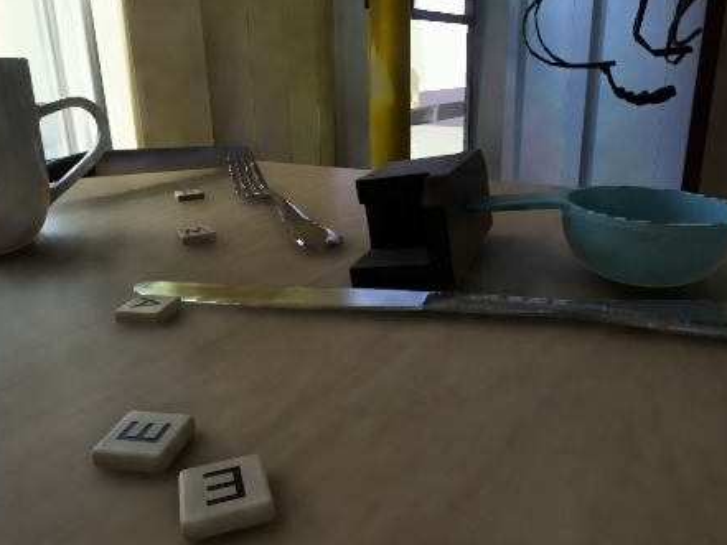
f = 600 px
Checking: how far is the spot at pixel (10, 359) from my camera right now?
around 205 mm
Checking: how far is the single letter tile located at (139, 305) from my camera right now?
around 234 mm
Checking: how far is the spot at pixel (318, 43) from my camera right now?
around 1064 mm
